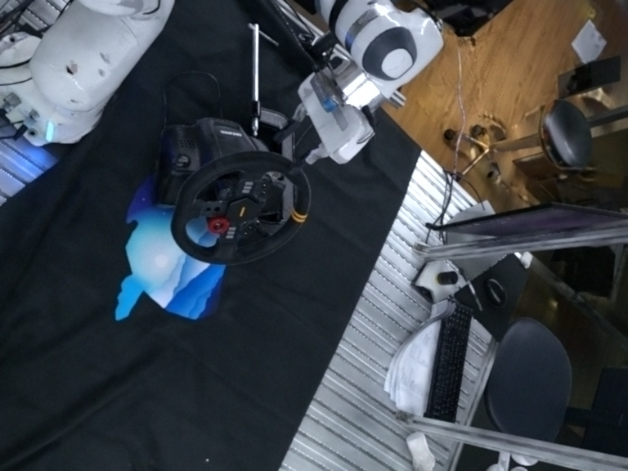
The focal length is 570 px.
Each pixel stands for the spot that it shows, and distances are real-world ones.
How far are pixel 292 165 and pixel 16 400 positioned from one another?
629mm

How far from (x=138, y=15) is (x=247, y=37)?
1.952 ft

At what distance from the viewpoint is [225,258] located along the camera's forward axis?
1149 millimetres

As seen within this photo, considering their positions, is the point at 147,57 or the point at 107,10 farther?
the point at 147,57

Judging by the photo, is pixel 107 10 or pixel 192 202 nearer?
pixel 107 10

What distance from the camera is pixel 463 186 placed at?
8.924 feet

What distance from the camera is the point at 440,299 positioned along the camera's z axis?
59.91 inches

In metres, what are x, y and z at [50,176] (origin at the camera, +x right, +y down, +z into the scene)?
(-0.486, -0.109, 1.060)

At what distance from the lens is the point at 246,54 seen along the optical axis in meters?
1.329

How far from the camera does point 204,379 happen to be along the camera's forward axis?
1.183 m

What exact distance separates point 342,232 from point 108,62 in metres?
0.767

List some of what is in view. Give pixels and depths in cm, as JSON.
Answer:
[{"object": "emergency stop button", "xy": [432, 278], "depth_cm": 151.4}, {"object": "black computer mouse", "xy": [496, 293], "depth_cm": 164.3}]

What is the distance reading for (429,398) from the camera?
1.478m

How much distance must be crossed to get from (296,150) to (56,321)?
0.646 m

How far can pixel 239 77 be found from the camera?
131.3 cm

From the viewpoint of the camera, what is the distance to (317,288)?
1.357m

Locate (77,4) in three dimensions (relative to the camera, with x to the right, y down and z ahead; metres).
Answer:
(-0.315, -0.307, 0.765)

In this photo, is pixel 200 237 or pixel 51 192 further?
pixel 200 237
